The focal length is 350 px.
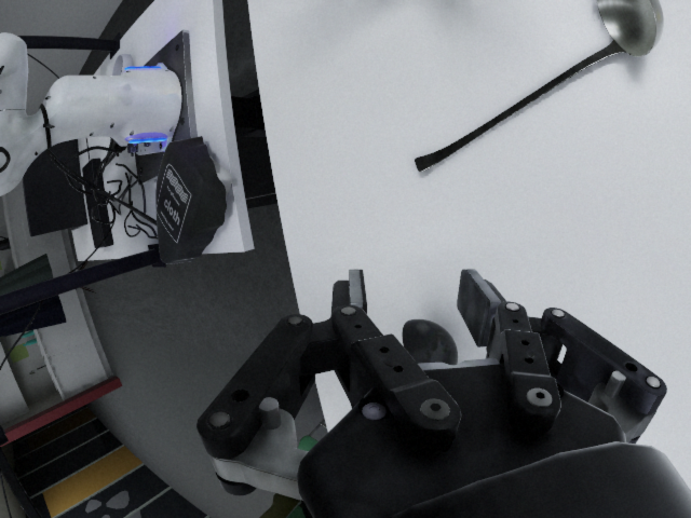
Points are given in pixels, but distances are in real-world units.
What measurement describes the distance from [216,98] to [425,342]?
49.0 centimetres

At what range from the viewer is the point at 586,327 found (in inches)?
4.08

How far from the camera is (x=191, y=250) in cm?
57.5

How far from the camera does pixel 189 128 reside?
54.1 cm

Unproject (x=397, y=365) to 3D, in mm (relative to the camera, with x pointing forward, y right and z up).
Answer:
(85, 13, -27)

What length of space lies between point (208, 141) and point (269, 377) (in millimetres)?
553

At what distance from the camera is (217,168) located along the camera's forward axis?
514mm

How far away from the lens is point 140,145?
63.0cm

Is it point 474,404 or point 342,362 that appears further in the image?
point 342,362

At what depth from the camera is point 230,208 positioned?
54.7 cm

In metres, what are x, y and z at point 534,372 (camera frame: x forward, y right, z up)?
(0.078, 0.050, -0.030)

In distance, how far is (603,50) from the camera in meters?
0.232

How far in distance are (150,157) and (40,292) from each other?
0.361 meters

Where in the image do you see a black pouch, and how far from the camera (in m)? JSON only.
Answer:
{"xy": [204, 192], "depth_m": 0.475}

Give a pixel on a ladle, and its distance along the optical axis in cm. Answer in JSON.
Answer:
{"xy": [632, 29], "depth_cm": 20.5}

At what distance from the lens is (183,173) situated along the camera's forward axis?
0.483m

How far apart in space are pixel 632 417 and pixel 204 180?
0.513m

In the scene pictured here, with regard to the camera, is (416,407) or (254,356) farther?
(254,356)
